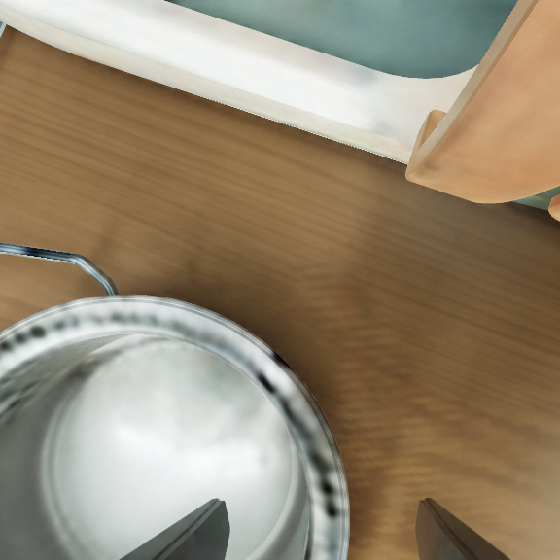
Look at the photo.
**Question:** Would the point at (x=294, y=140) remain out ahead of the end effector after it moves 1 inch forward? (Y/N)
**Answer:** Y.

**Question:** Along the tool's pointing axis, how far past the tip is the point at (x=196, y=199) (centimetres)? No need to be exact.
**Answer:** 6 centimetres.

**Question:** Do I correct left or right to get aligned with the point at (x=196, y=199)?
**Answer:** Left.

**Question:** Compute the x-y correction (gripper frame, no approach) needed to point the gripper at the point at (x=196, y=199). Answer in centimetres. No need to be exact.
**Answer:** Left by 4 centimetres / up by 5 centimetres.

